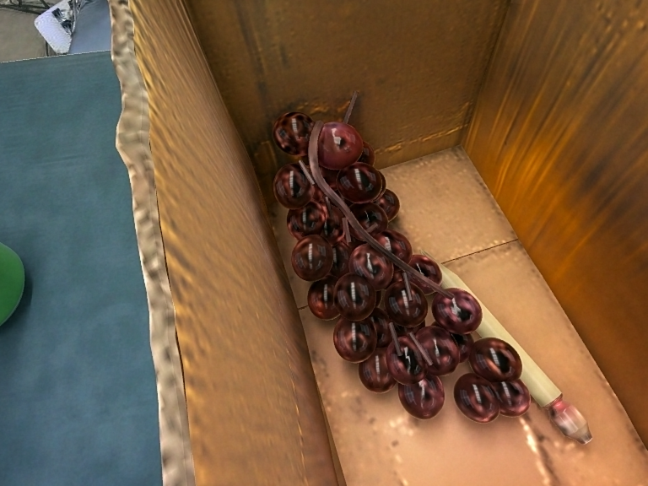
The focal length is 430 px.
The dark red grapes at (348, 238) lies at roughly 0.17 meters from the camera.
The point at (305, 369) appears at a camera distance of 0.17 meters.
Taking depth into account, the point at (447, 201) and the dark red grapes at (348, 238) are 0.08 meters apart.
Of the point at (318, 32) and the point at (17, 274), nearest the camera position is the point at (318, 32).
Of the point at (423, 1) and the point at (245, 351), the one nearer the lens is the point at (245, 351).
